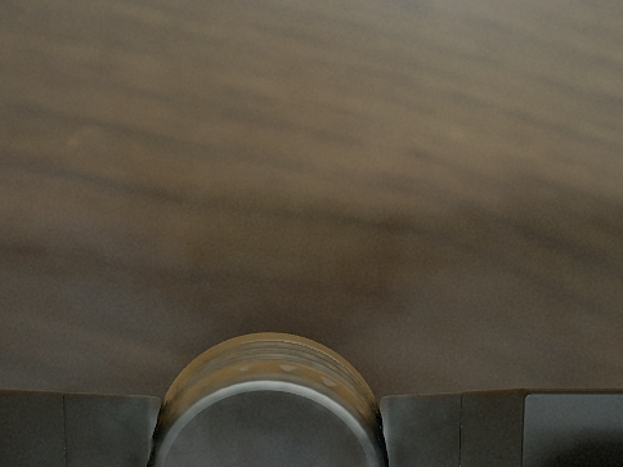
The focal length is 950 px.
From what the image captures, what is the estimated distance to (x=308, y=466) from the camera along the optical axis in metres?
0.144

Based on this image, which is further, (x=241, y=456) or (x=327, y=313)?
(x=327, y=313)

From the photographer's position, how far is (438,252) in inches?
6.97

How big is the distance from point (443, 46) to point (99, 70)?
59 millimetres

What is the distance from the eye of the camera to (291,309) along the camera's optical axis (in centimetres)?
18.1

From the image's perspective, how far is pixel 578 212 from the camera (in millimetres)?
175

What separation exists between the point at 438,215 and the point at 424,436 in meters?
0.053

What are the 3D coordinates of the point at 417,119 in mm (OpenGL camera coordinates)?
(19, 20, -168)

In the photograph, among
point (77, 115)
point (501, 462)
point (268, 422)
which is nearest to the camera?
point (501, 462)

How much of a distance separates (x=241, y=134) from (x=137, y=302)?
3.9 centimetres

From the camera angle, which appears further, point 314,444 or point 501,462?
point 314,444

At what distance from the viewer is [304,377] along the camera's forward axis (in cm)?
14.3

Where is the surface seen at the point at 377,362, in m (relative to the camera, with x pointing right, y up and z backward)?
(0.013, -0.025, -0.185)

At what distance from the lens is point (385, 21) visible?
161 mm

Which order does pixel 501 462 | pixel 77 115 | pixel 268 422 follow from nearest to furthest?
pixel 501 462
pixel 268 422
pixel 77 115

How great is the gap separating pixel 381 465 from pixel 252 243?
1.98 inches

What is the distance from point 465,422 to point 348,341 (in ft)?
0.230

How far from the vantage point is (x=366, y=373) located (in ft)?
0.610

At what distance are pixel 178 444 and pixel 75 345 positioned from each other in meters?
0.048

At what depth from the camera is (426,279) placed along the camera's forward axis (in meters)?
0.179

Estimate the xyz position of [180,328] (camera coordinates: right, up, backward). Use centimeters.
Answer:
(-2.5, -1.8, -18.1)

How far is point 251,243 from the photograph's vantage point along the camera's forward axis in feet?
0.576

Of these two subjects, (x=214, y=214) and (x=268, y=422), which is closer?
(x=268, y=422)
